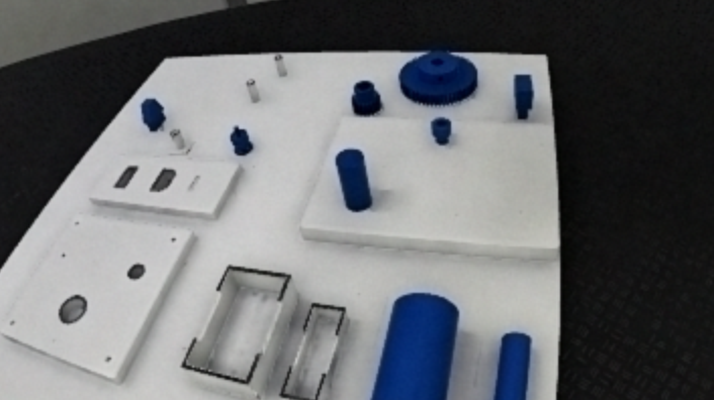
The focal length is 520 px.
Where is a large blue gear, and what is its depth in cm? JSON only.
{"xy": [454, 85], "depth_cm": 38.7}
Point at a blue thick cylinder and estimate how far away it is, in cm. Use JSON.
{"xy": [423, 350], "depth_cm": 21.3}
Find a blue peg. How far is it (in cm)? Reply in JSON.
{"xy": [350, 160], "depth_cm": 28.7}
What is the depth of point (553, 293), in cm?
25.3
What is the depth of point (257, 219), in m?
0.336
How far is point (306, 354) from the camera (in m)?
0.256
